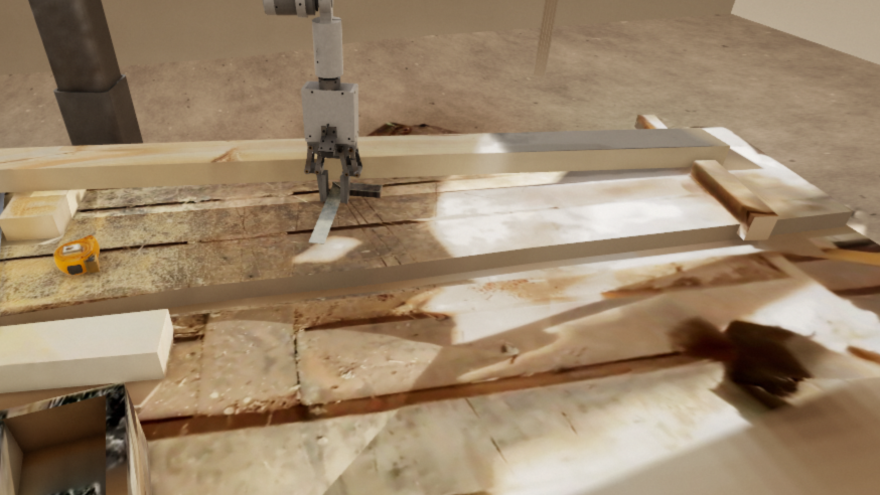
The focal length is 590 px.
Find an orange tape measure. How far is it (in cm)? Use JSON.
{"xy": [72, 264], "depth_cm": 96.7}
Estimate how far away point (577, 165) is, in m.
1.227
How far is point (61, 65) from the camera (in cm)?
142.8
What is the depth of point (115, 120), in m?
1.507
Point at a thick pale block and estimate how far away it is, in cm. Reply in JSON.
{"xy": [13, 352], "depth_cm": 81.6}
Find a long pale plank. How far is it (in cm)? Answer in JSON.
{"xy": [678, 152], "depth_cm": 123.7}
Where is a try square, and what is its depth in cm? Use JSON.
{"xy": [331, 200], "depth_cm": 111.4}
